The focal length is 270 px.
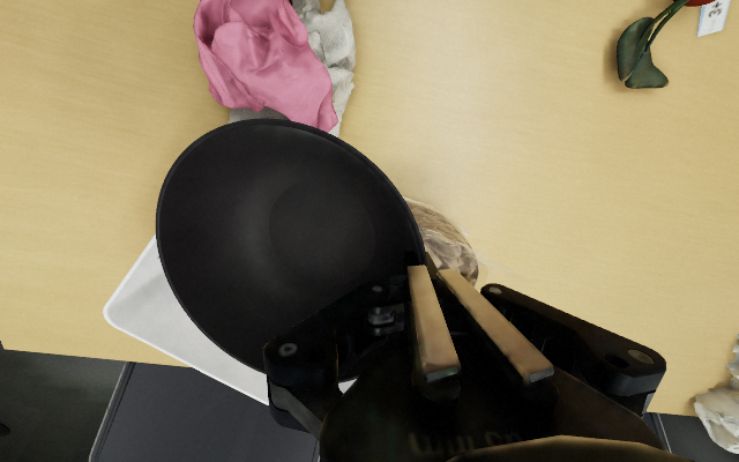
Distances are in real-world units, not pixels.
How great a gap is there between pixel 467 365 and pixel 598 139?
0.547 metres

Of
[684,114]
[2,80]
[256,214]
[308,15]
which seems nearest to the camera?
[256,214]

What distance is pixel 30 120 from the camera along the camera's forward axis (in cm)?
40.0

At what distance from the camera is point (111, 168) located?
1.416ft

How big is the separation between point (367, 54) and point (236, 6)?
0.177 metres

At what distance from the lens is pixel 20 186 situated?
436mm

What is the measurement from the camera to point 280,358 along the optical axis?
80 mm

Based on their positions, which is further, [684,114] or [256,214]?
[684,114]

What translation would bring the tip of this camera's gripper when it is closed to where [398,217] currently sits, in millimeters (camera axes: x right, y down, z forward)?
(-9, -32, 12)

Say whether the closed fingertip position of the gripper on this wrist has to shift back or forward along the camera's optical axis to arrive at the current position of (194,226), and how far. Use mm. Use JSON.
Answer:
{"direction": "forward", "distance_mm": 19}

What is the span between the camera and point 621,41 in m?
0.375

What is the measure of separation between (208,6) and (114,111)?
24.0 cm

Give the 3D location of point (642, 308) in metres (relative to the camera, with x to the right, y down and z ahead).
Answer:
(0.615, 0.175, 0.603)

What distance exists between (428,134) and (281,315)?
0.353m

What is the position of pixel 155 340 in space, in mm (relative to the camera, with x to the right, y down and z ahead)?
(-304, 155, 381)

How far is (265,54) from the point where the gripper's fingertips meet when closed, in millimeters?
294

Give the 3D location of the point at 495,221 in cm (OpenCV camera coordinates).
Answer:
(23.6, -1.8, 50.0)

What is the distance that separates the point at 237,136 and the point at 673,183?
0.713 metres

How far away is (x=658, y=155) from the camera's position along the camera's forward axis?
0.465 meters

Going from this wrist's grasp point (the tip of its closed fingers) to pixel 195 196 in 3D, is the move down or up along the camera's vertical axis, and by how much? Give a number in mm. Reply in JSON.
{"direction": "up", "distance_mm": 45}

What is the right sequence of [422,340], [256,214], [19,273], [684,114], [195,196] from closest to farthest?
[422,340]
[195,196]
[256,214]
[684,114]
[19,273]

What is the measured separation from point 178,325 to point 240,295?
0.291 meters

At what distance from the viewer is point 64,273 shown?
0.501 m

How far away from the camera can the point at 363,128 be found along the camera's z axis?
1.397 feet

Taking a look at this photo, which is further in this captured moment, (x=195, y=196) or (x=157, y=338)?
(x=157, y=338)

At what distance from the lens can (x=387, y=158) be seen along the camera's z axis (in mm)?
446

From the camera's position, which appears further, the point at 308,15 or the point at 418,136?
the point at 418,136
